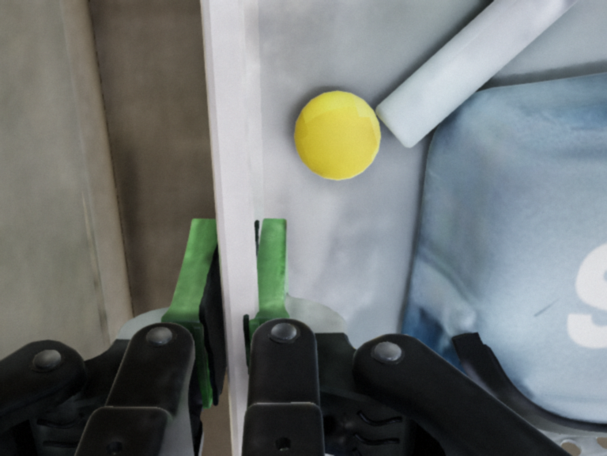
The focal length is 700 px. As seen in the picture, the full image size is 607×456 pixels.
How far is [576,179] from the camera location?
172 mm

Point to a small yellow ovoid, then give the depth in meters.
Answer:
(336, 141), 0.182 meters

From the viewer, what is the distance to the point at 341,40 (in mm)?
187

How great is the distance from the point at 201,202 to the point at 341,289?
8.0 cm

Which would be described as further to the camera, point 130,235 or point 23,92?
point 130,235

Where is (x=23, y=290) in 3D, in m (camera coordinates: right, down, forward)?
(-0.062, 0.014, 0.153)

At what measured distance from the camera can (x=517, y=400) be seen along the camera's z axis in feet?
0.691

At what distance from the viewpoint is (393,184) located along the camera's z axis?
212 mm

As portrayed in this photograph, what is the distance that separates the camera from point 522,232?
18.0 cm

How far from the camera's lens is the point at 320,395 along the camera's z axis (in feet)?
0.400

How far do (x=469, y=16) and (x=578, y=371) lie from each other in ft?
0.354

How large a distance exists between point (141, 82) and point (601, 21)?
0.153m

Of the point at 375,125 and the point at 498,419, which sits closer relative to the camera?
the point at 498,419

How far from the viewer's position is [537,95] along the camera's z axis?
0.605 ft

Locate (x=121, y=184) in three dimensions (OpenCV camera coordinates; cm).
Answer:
(-7.0, -1.7, 26.8)

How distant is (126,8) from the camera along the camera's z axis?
238 mm

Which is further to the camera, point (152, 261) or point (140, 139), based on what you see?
point (152, 261)

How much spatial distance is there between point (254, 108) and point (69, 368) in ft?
0.315
